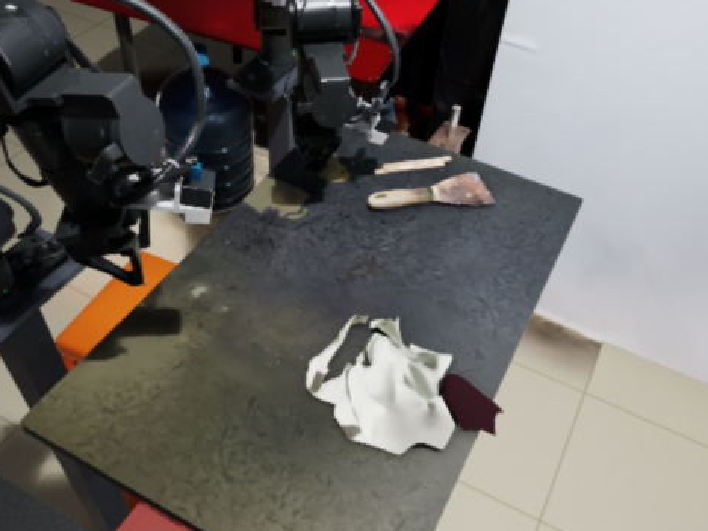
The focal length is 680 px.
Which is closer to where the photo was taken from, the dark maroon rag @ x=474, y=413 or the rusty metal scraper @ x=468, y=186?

The dark maroon rag

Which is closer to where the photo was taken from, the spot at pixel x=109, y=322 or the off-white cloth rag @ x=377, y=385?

The off-white cloth rag @ x=377, y=385

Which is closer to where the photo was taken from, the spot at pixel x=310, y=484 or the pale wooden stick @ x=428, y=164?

The spot at pixel x=310, y=484

